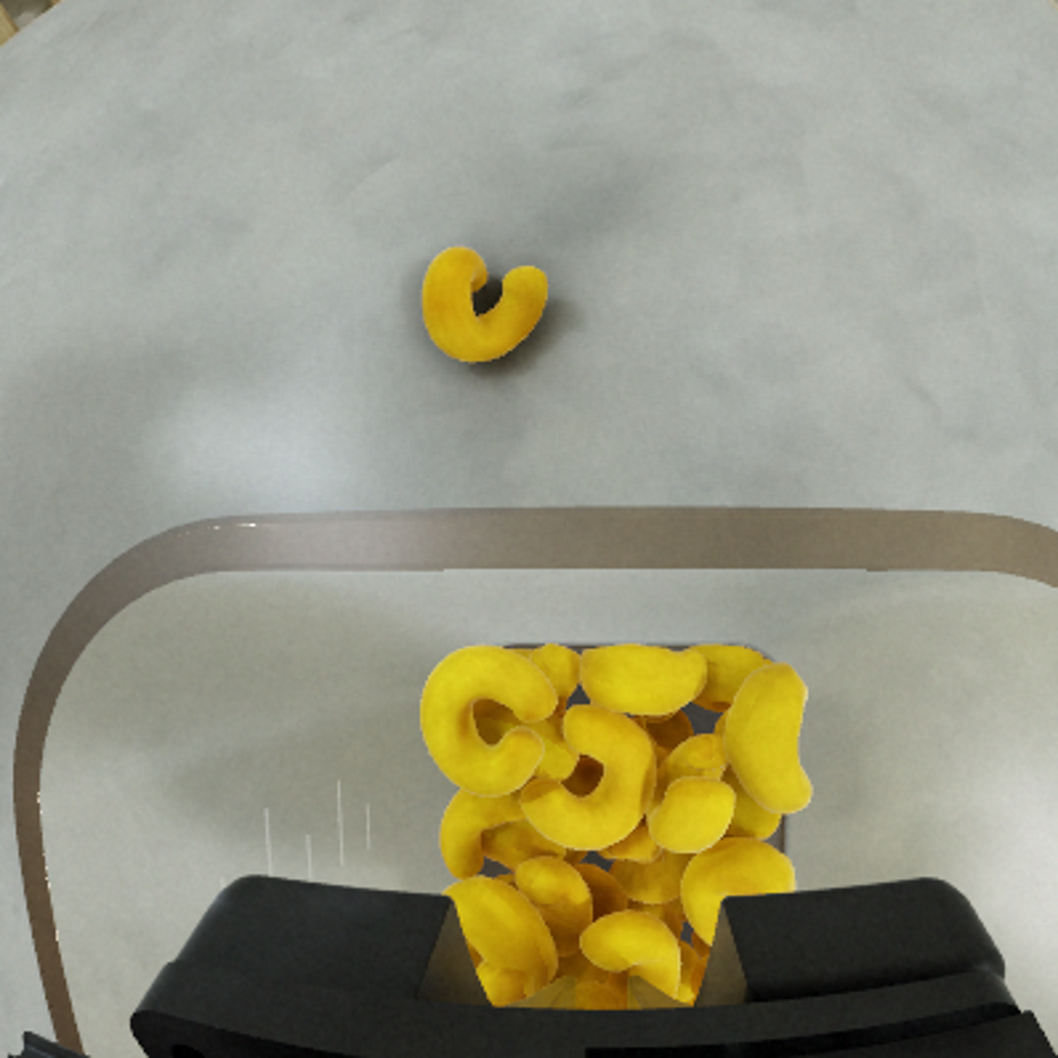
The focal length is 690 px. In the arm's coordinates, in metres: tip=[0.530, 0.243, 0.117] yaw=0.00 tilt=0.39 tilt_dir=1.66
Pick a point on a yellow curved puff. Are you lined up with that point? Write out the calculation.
Yellow curved puff: at (493, 671)
Spot straight below the gripper: (606, 945)
Error right in the picture ≈ -0.022 m
Error up in the picture ≈ 0.075 m
Picture right, in the arm's axes = (cos(yaw), sin(yaw)) = (cos(0.00), sin(0.00)) = (1.000, 0.000)
Picture up, in the arm's axes = (-sin(yaw), cos(yaw)) = (0.000, 1.000)
Move = error right × picture right + error up × picture up = -0.022 × (1.000, 0.000) + 0.075 × (0.000, 1.000) = (-0.022, 0.075) m
Goal = tip + move = (0.530, 0.243) + (-0.022, 0.075) = (0.508, 0.318) m
Distance to move = √((-0.022)² + 0.075²) = 0.078 m
Lined up (within 0.02 m)? 0.078 ≥ 0.02, so no
